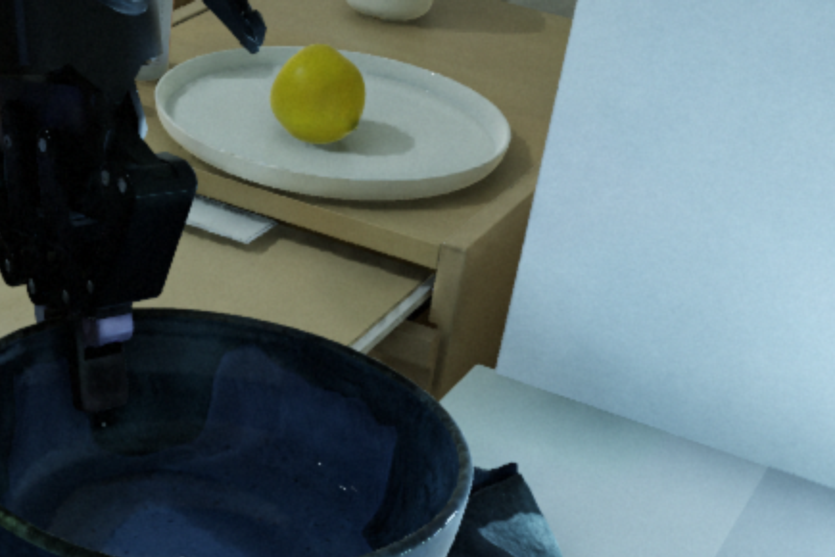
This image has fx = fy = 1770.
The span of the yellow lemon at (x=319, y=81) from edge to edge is 69 mm.
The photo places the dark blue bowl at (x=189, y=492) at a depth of 673 mm.
